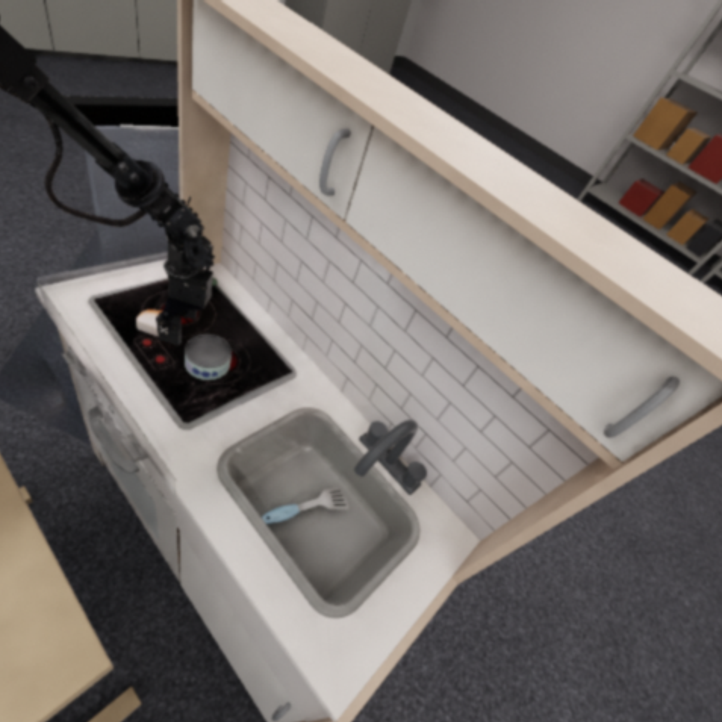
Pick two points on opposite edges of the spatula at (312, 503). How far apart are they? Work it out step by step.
Real span ~ 11.2 cm
Edge pixels: (267, 512), (345, 497)
Span in the image = sqrt((345 - 267)**2 + (512 - 497)**2) = 79 px
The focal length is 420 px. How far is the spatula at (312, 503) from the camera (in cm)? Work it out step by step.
Distance from the camera = focal length * real span / span in the image = 420 * 11.2 / 79 = 59.5 cm
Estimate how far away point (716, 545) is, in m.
1.455
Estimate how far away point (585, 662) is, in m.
1.059
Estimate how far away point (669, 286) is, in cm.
29.3
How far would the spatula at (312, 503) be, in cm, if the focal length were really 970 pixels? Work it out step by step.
Distance from the camera = focal length * real span / span in the image = 970 * 11.2 / 79 = 137.5 cm
